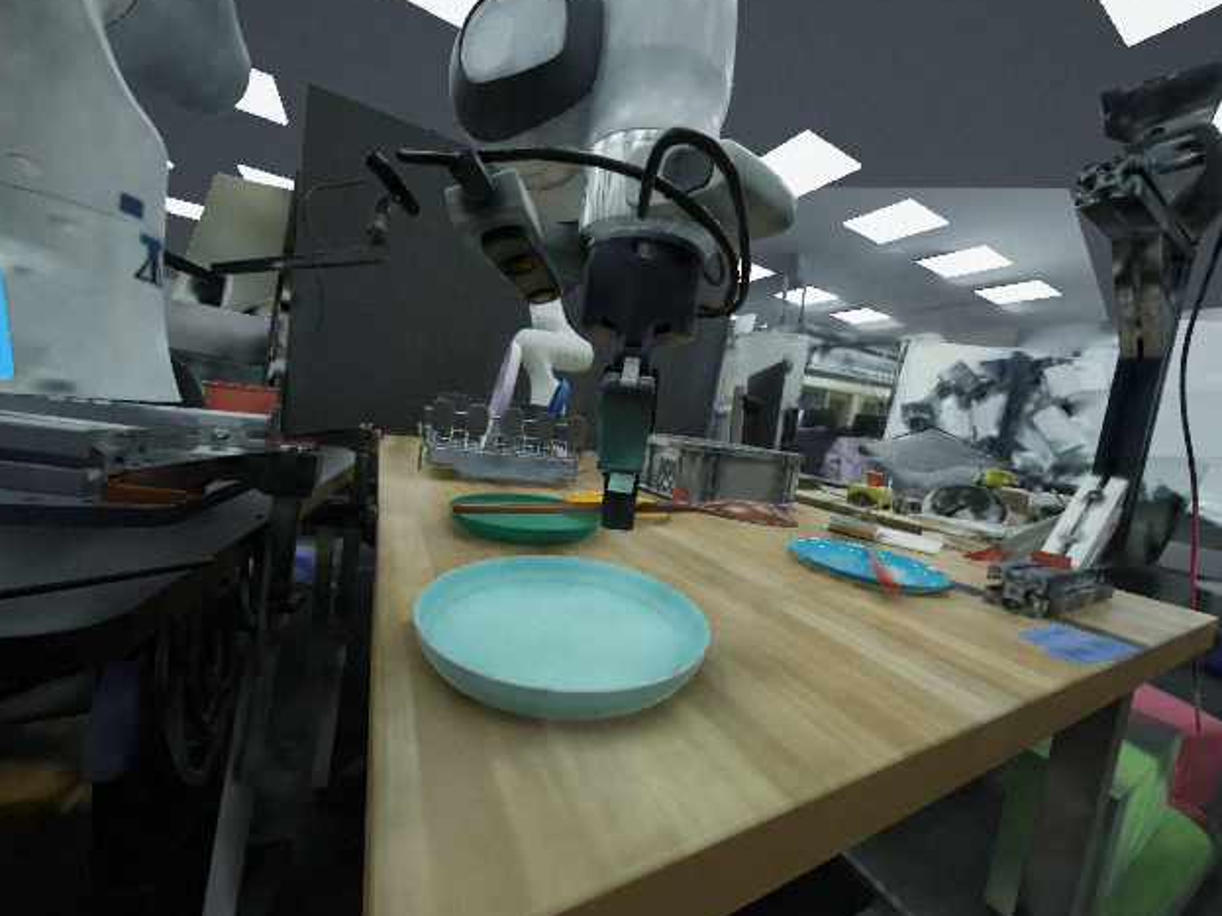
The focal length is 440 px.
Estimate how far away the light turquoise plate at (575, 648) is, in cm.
25.8
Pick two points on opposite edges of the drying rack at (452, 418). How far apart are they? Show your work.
Actual size ~ 32.6 cm
Opposite edges: (421, 429), (584, 447)
Apparent size = sqrt((584 - 421)**2 + (447 - 429)**2) = 164 px
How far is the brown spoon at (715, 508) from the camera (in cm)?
27.9
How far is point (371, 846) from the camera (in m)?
0.143
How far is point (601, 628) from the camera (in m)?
0.301
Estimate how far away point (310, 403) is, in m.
1.438
